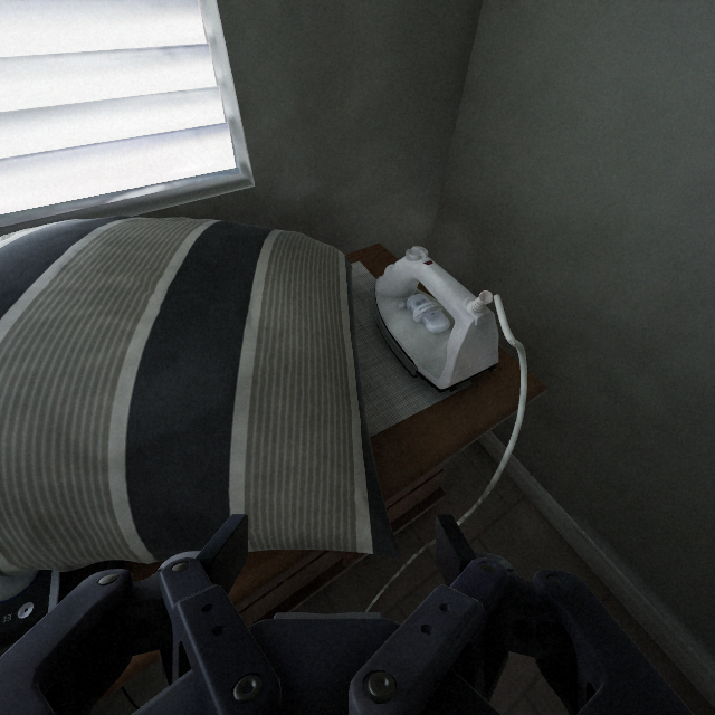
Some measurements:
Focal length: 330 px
Where's the white iron at (421,340) relative to the claw, left or right?
Options: left | right
right
Where's the white iron cord at (523,371) relative to the claw, left or right?
Options: left | right
right
Where's point (334,337) relative to the claw, left or right?
Options: right | left
left
Where's point (453,365) relative to the claw, left or right?
Options: left | right
right
